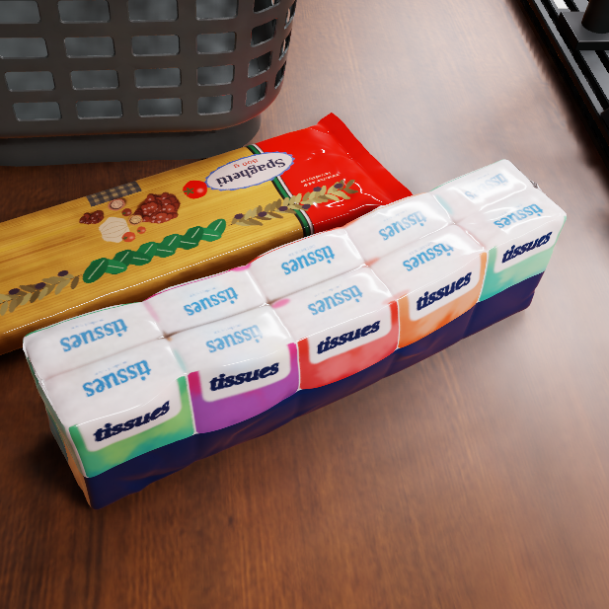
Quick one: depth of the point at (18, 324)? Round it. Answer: 42 cm
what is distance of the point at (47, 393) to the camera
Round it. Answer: 33 cm
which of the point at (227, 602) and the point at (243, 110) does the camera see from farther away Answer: The point at (243, 110)
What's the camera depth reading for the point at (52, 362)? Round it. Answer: 34 cm
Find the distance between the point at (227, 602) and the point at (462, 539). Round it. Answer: 11 cm
